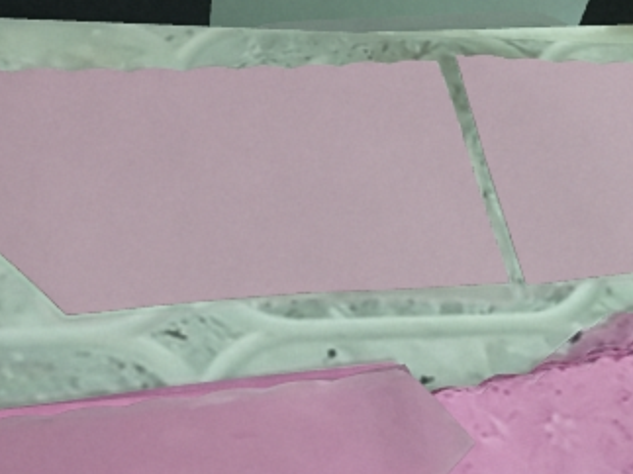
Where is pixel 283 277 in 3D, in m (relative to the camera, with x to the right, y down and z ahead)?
(-0.011, 0.014, 0.391)

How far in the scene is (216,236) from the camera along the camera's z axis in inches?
15.67

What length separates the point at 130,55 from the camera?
17.70 inches

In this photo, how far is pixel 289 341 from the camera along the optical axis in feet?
1.232

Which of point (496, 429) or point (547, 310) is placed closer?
point (496, 429)

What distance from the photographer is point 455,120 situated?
451mm

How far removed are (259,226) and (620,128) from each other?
16.3cm

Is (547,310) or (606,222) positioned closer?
(547,310)

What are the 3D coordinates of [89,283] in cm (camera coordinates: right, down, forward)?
(-7.5, 1.5, 37.9)

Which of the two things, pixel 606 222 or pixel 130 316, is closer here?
pixel 130 316

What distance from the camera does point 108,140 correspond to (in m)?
0.419

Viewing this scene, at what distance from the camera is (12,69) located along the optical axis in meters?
0.436

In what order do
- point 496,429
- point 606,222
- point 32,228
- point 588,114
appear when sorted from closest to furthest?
point 496,429 → point 32,228 → point 606,222 → point 588,114

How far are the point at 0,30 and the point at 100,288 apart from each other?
129 millimetres

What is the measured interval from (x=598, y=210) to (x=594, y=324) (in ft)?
0.179

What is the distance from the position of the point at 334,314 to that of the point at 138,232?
73 millimetres

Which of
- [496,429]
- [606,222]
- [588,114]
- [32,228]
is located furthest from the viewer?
[588,114]

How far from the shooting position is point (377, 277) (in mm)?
396

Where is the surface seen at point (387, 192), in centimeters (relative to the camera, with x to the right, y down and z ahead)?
(2.7, -1.7, 42.2)

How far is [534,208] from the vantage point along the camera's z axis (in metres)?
0.427

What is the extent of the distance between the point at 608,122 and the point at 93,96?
0.207 metres

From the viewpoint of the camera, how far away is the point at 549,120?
0.459m
